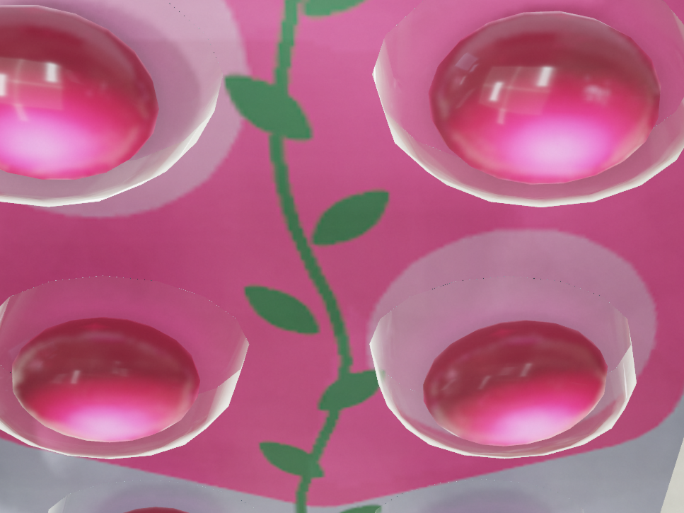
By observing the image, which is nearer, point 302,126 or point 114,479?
point 302,126

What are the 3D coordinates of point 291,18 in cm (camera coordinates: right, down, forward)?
(-0.4, -1.7, 6.6)

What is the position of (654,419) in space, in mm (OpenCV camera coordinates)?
(31, 16, 91)

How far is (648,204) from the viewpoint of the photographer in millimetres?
76

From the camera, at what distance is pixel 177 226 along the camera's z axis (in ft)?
0.255

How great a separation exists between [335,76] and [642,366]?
0.041 meters

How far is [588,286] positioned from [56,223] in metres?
0.045

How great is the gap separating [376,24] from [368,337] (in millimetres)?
30

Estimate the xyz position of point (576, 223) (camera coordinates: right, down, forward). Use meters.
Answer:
(0.019, -0.003, 0.077)

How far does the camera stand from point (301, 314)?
83mm

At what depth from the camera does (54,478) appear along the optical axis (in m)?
0.097

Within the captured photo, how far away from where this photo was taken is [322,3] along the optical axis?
66 mm

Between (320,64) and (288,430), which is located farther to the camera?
(288,430)

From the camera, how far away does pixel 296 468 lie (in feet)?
0.314

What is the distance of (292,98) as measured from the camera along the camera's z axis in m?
0.070

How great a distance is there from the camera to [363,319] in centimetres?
8.3

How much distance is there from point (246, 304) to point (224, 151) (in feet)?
0.051

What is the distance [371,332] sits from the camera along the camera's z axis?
8.4 cm
